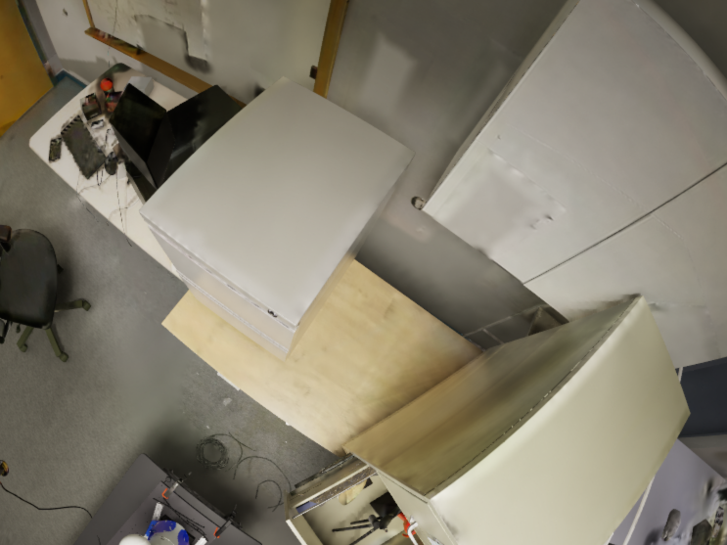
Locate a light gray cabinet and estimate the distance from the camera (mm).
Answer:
(291,237), 663 mm

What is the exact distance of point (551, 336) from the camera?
989mm

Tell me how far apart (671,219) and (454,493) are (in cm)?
66.5

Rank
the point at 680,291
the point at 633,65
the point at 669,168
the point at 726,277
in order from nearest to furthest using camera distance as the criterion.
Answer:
the point at 633,65, the point at 669,168, the point at 726,277, the point at 680,291

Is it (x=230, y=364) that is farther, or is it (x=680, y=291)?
(x=230, y=364)

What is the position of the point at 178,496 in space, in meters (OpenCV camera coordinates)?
(-0.705, 0.858, 1.103)

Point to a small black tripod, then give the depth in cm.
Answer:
[381, 524], 80.0 cm

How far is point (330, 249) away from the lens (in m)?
0.673

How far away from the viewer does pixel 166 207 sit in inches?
24.49

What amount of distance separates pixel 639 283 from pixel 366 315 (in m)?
0.932

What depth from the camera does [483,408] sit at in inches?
29.94

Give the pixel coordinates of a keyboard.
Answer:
[87, 155]

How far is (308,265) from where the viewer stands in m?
0.653

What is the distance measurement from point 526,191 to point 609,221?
20.0 centimetres

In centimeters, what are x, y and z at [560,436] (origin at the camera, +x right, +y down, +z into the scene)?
(35.8, 29.9, 55.8)

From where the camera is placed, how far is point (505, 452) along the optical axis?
52.7 cm

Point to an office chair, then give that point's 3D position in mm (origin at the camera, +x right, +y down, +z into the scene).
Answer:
(26,283), at (-1814, 62, 1398)

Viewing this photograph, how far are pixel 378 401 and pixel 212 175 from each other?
0.954 metres

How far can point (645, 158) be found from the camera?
0.510m

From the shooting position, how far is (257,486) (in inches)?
71.08

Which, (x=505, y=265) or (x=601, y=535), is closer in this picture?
(x=601, y=535)

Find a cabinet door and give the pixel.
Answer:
[603, 143]
